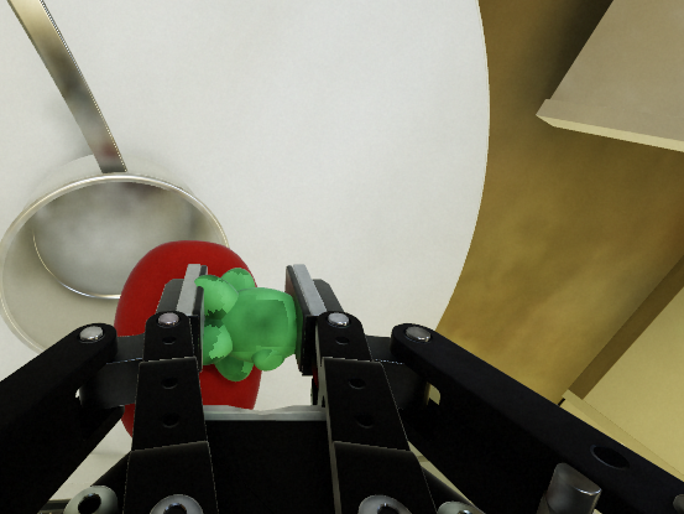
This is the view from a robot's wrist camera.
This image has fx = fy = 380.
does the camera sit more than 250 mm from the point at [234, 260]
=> No
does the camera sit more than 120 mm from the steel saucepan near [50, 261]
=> Yes
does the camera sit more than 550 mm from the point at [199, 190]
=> No
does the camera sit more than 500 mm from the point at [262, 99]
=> No
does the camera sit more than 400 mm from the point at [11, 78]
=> No
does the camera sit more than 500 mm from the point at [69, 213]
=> No
